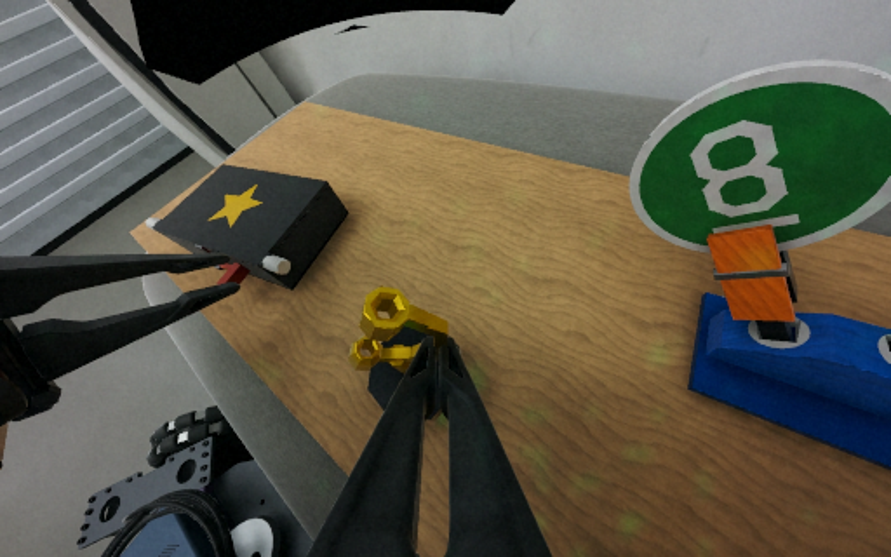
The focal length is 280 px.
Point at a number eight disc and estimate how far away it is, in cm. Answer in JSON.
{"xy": [824, 129], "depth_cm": 7.3}
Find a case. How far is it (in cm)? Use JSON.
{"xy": [281, 228], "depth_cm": 20.2}
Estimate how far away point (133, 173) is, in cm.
110.3
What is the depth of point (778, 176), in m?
0.084
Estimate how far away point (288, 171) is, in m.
0.310
